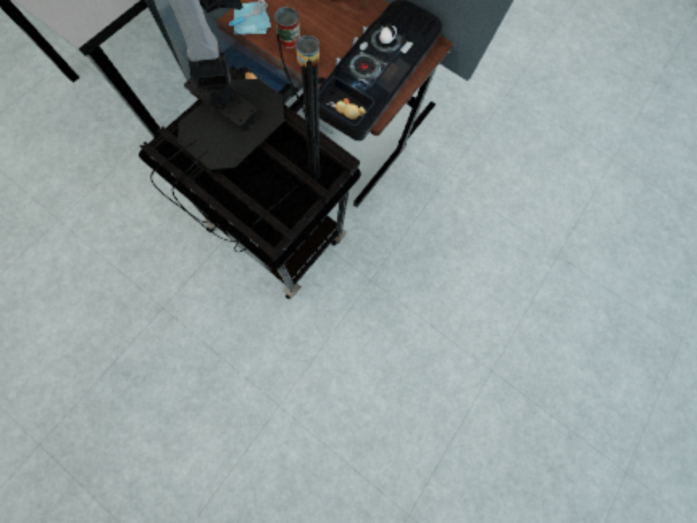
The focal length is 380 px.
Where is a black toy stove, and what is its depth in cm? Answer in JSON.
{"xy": [379, 83], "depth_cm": 104.1}
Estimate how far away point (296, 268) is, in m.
1.436
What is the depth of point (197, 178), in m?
1.003
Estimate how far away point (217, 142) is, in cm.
97.7
